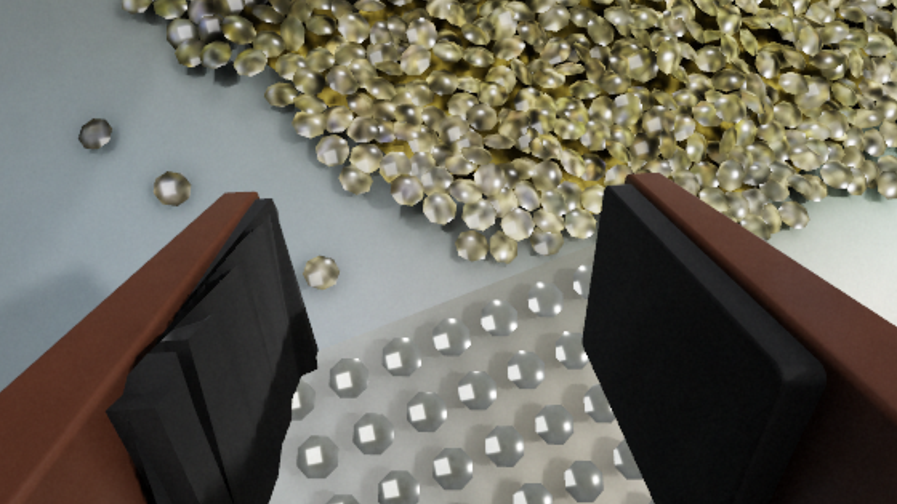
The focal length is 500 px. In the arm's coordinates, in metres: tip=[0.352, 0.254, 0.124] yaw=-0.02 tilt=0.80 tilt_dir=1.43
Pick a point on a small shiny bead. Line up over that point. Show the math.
Small shiny bead: at (168, 192)
Going straight down, the gripper lands at: (403, 357)
Error right in the image ≈ -0.082 m
Error up in the image ≈ 0.062 m
Image right, in the arm's axes = (cos(yaw), sin(yaw)) = (cos(-0.02), sin(-0.02)) = (1.000, -0.020)
Image up, in the arm's axes = (-sin(yaw), cos(yaw)) = (0.020, 1.000)
Move = error right × image right + error up × image up = -0.082 × (1.000, -0.020) + 0.062 × (0.020, 1.000) = (-0.081, 0.064) m
Target = tip + move = (0.352, 0.254) + (-0.081, 0.064) = (0.271, 0.318) m
Distance to move = √((-0.081)² + 0.064²) = 0.103 m
Lined up before the move (within 0.02 m)? 0.103 ≥ 0.02, so no
